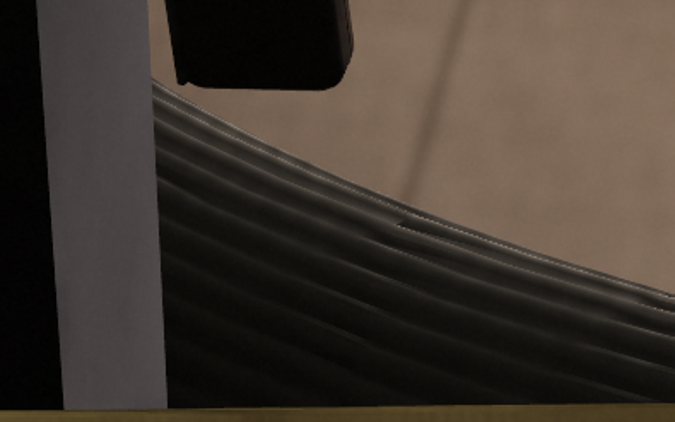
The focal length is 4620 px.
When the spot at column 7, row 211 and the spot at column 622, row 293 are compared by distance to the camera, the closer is the spot at column 7, row 211.
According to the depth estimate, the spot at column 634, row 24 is 2.40 metres from the camera.
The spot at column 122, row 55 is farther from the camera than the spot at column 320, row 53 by 0.77 metres.
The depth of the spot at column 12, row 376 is 1.31 metres.
